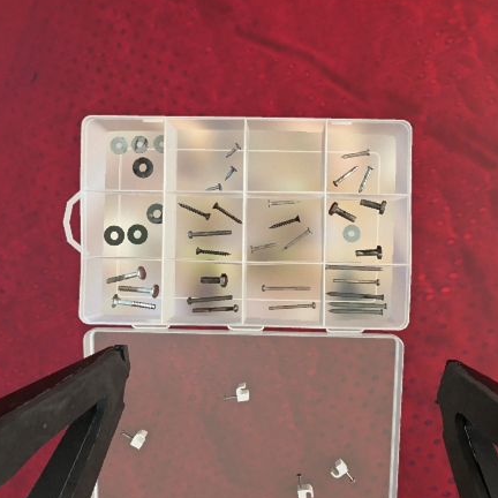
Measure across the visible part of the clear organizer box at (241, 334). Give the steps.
Actual size ≈ 23.9 cm
Endpoints: (86, 333), (398, 337)
Size in the image = √((398 - 86)² + (337 - 333)²) = 312 px
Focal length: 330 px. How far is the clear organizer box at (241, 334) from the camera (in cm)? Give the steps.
Distance = focal length · actual size / size in the image = 330 · 23.9 / 312 = 25.3 cm
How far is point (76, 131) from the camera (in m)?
0.269
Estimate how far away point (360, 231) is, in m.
0.261
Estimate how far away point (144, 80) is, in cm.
26.8
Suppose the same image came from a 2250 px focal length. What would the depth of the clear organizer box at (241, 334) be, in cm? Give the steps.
Distance = focal length · actual size / size in the image = 2250 · 23.9 / 312 = 172.4 cm
